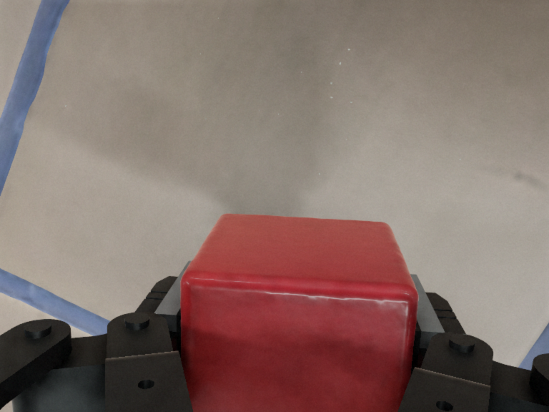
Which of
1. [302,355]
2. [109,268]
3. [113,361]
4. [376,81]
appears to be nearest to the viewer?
[113,361]

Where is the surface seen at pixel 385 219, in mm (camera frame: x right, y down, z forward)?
(45, 5, 224)

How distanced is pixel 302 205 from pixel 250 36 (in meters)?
0.069

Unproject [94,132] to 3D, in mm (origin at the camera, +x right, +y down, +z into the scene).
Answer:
(-73, -30, 224)

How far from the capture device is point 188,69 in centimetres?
21.5

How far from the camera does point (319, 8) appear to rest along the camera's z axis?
0.678ft

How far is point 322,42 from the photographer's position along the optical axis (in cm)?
21.0

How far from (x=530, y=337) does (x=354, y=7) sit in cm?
15.2

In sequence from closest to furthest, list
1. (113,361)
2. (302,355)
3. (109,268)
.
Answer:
(113,361), (302,355), (109,268)

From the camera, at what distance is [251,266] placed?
0.118 meters

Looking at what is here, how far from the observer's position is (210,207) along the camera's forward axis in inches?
8.97

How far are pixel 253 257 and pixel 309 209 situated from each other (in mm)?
104

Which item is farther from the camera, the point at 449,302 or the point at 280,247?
the point at 449,302

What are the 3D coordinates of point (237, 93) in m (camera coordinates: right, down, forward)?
(-0.014, -0.044, 0.216)

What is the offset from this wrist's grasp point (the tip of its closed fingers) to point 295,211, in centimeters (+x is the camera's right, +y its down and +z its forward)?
(0.2, -2.5, 7.2)

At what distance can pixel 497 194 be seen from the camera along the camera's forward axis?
218 millimetres

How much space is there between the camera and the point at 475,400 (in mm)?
84

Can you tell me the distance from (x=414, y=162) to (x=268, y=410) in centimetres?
12.9

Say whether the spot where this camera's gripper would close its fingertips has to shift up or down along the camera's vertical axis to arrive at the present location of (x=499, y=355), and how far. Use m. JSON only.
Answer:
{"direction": "down", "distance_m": 0.036}

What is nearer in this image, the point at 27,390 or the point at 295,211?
the point at 27,390

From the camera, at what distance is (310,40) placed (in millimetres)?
210

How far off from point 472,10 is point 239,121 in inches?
3.77

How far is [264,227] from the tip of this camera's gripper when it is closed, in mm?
25

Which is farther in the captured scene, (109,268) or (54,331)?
(109,268)

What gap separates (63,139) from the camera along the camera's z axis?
225 mm

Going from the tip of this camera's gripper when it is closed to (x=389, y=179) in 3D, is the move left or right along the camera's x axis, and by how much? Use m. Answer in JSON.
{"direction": "right", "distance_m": 0.039}

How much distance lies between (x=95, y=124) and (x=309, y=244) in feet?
0.419
